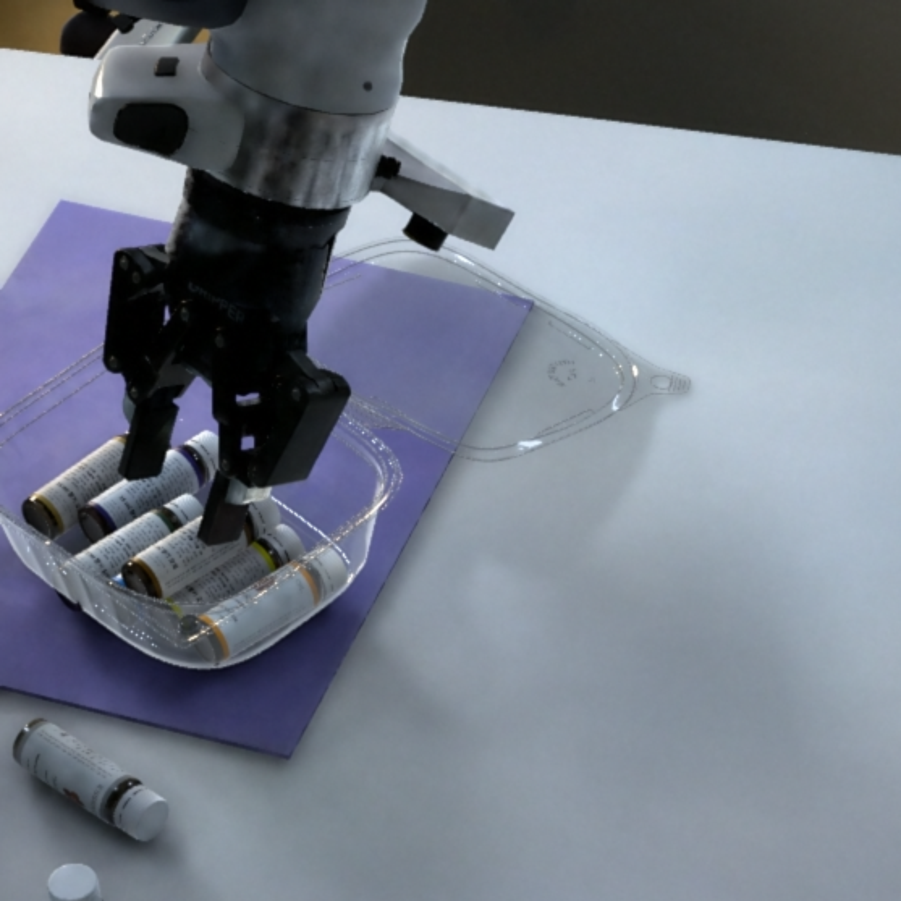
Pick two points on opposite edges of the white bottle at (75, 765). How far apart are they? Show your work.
Physical span ≈ 2.3 cm
Opposite edges: (59, 791), (88, 747)
Span in the image = √((88 − 59)² + (791 − 747)²) = 53 px
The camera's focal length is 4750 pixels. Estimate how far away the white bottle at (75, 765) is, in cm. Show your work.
Depth = focal length × physical span ÷ span in the image = 4750 × 2.3 ÷ 53 = 206.1 cm
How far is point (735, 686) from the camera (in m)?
2.18
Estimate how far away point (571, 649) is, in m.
2.20
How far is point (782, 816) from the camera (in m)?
2.12
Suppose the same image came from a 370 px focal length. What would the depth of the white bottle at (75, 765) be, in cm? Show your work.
Depth = focal length × physical span ÷ span in the image = 370 × 2.3 ÷ 53 = 16.1 cm
